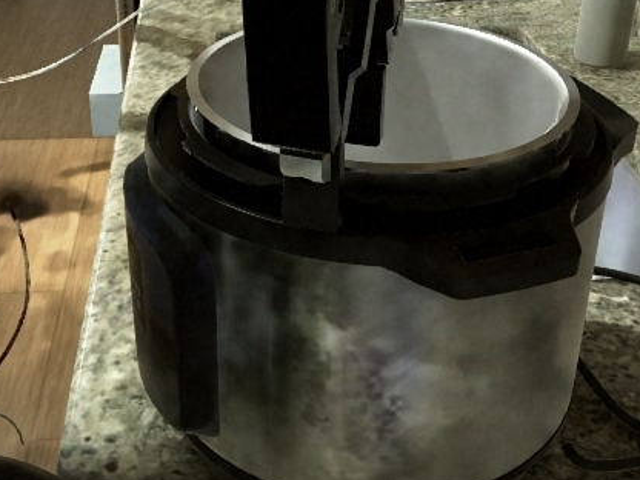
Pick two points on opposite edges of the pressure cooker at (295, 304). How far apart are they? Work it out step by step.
Physical size: about 21.7 cm
Opposite edges: (132, 304), (587, 306)
Apparent size = sqrt((587 - 132)^2 + (306 - 304)^2) = 455 px
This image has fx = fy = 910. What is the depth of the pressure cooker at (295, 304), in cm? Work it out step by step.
Distance from the camera = focal length * physical size / apparent size = 910 * 21.7 / 455 = 43.4 cm
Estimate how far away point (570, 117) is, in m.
0.424
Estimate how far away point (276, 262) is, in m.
0.379
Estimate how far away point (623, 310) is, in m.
0.640
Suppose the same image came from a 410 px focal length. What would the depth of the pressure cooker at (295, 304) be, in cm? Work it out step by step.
Distance from the camera = focal length * physical size / apparent size = 410 * 21.7 / 455 = 19.6 cm
